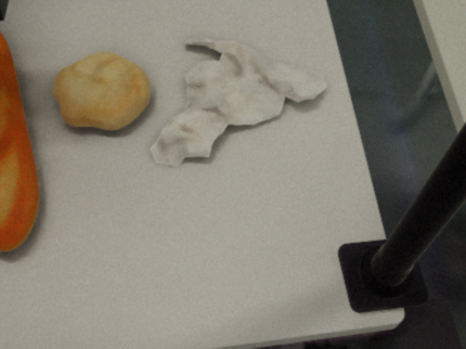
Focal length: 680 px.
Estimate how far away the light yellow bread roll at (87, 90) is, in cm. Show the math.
Real size ≈ 10.5 cm
Edge pixels: (53, 90), (150, 90)
Size in the image = 150 − 53 = 97 px
Depth = focal length × real size / size in the image = 680 × 10.5 / 97 = 73.6 cm
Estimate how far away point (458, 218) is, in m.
1.652
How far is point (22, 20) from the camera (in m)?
0.825
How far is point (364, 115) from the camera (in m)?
1.769
